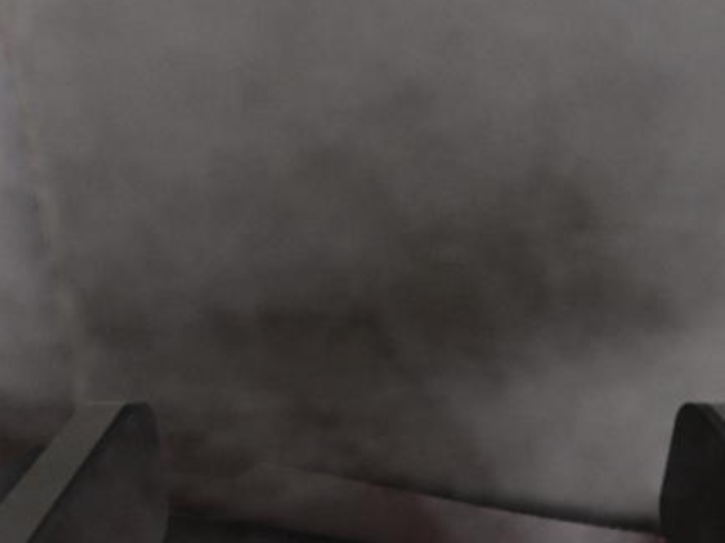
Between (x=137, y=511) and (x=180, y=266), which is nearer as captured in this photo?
(x=137, y=511)

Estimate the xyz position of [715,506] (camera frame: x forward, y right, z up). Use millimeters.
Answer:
(68, 40, -27)

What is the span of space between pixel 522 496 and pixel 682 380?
0.056 meters

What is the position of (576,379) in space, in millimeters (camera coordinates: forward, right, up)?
(121, 43, -22)

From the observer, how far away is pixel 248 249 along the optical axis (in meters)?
0.099

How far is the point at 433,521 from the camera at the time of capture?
0.159 metres

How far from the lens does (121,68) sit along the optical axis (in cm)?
7.8

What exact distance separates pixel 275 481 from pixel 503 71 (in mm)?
116

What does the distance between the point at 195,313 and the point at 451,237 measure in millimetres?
48

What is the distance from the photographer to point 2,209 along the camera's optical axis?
0.104 metres

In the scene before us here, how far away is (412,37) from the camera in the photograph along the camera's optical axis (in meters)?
0.073

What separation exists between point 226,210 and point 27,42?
0.108 ft

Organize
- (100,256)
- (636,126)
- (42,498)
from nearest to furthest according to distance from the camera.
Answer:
(42,498), (636,126), (100,256)

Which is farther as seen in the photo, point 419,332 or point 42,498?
point 419,332

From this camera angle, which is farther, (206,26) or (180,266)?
(180,266)

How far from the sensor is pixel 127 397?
0.427ft

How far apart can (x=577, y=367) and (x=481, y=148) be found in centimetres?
5.6

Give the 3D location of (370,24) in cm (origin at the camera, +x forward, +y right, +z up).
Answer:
(7.2, 0.1, 3.0)

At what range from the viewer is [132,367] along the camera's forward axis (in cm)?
12.3

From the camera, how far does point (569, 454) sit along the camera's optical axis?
0.462ft

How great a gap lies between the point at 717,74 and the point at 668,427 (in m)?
0.085

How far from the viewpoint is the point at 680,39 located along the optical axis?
7.2 centimetres

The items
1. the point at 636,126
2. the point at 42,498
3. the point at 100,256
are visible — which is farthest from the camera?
the point at 100,256
